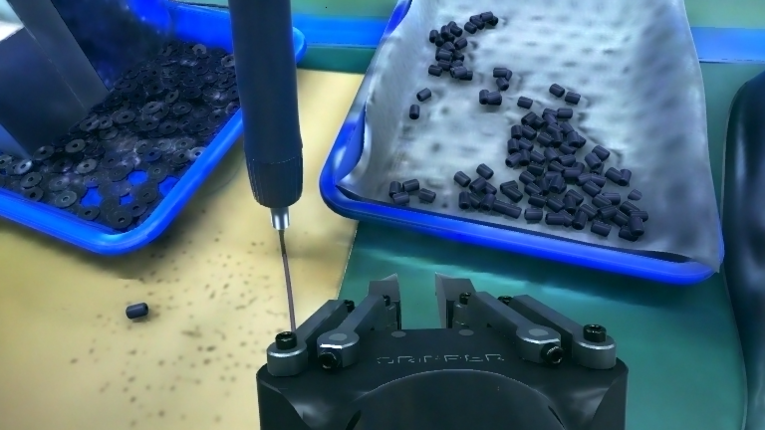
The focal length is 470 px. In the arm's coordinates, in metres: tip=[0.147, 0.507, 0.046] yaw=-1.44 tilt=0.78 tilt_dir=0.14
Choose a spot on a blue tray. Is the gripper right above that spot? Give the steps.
Blue tray: at (78, 236)
Going straight down, the gripper lands at: (412, 325)
Gap right in the picture ≈ -0.202 m
Gap up in the picture ≈ 0.048 m
Picture right, in the arm's axes = (cos(yaw), sin(yaw)) = (cos(-1.44), sin(-1.44)) = (0.130, -0.991)
Picture up, in the arm's axes = (-sin(yaw), cos(yaw)) = (0.991, 0.130)
Move = gap right · picture right + gap up · picture up = -0.202 · (0.130, -0.991) + 0.048 · (0.991, 0.130) = (0.021, 0.206) m
Goal = tip + move = (0.147, 0.507) + (0.021, 0.206) = (0.168, 0.713) m
Distance to move = √(0.021² + 0.206²) = 0.207 m
Lined up (within 0.02 m)? 0.207 ≥ 0.02, so no
